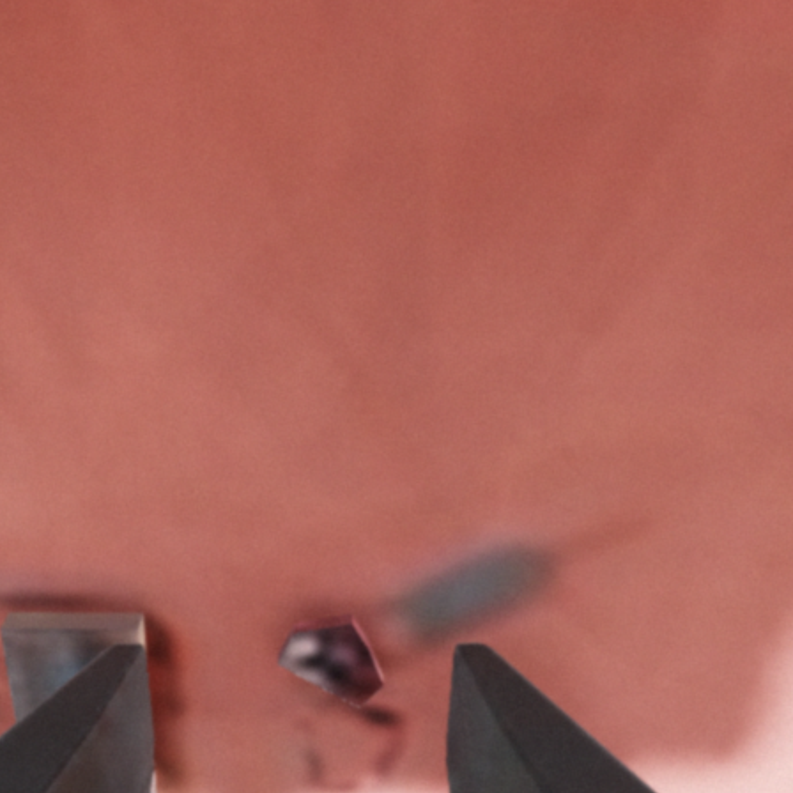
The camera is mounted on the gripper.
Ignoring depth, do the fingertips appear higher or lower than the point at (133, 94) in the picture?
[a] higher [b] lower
b
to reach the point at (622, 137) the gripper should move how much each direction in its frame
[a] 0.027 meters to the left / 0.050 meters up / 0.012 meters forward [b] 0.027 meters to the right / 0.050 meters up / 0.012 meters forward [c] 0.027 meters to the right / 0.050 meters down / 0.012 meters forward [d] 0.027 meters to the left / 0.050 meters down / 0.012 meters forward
b
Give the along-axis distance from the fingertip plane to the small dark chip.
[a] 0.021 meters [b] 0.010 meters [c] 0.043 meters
b
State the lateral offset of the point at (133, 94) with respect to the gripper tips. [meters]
0.014 meters to the left.
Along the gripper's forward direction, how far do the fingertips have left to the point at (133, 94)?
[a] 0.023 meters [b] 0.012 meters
b
